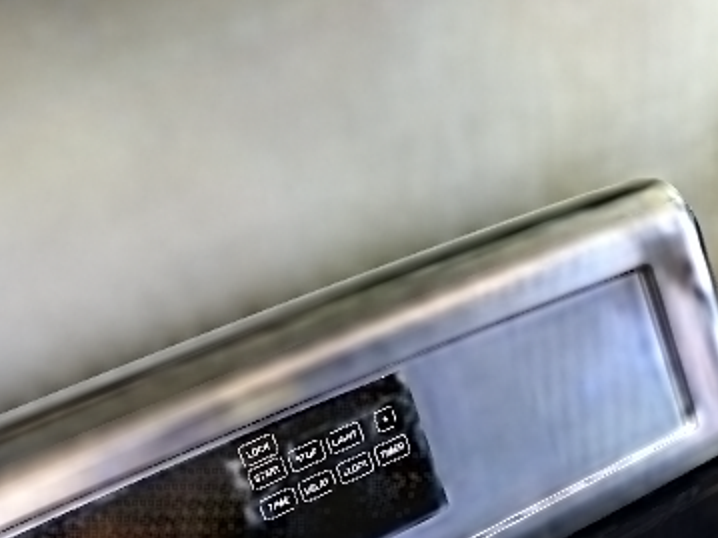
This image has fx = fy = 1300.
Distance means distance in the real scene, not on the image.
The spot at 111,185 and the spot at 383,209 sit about 174 millimetres from each other.
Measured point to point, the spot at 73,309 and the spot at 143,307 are 41 millimetres apart.
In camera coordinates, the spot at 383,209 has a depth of 836 millimetres.
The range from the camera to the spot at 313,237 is 820 millimetres.
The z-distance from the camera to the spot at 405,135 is 834 millimetres.
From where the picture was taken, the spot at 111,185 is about 763 millimetres away.
